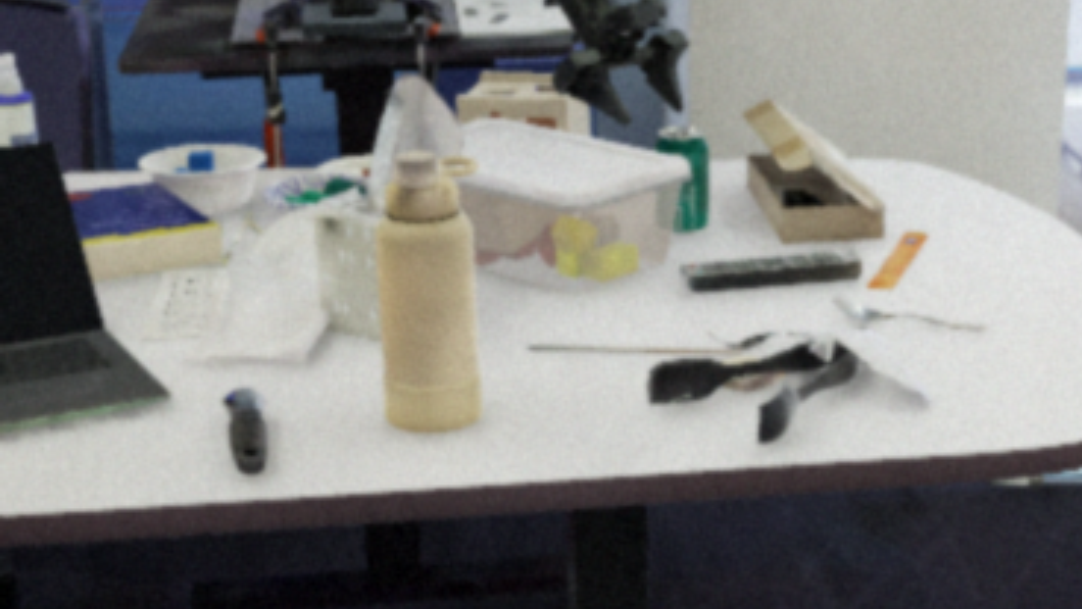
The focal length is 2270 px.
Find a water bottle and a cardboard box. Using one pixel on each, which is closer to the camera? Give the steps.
Water bottle: pixel (416, 386), depth ≈ 210.9 cm
Cardboard box: pixel (830, 172), depth ≈ 266.4 cm
Comparison: 210.9 < 266.4
Closer to the camera: water bottle
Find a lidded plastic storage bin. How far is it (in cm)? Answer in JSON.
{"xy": [604, 251], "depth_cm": 252.3}
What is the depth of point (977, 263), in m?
2.631
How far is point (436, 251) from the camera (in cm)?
206.3
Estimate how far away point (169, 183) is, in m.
2.793
